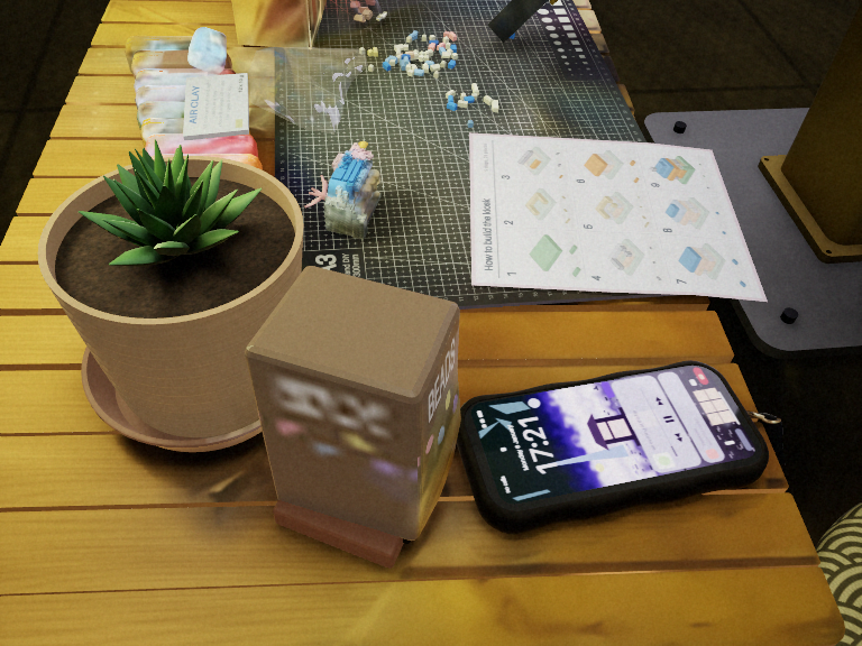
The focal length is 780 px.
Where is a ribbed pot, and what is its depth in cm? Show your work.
Pixel: (171, 262)
Edge pixels: (127, 404), (198, 156)
Apparent span = √((198 − 127)² + (404 − 156)²) = 258 px
Actual span ≈ 13.8 cm
Distance from the camera = focal length × actual span / apparent span = 780 × 13.8 / 258 = 41.7 cm
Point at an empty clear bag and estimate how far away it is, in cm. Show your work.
Pixel: (291, 85)
Edge pixels: (255, 52), (345, 95)
Apparent span = √((345 − 255)² + (95 − 52)²) = 100 px
Actual span ≈ 8.8 cm
Distance from the camera = focal length × actual span / apparent span = 780 × 8.8 / 100 = 68.6 cm
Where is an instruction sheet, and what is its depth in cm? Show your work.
Pixel: (635, 200)
Edge pixels: (470, 208), (738, 223)
Apparent span = √((738 − 470)² + (223 − 208)²) = 268 px
Actual span ≈ 19.8 cm
Distance from the camera = focal length × actual span / apparent span = 780 × 19.8 / 268 = 57.6 cm
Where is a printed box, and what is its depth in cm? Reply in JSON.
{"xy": [388, 413], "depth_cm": 30.5}
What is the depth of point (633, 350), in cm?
49.2
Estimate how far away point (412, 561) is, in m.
0.388
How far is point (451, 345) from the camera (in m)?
0.331
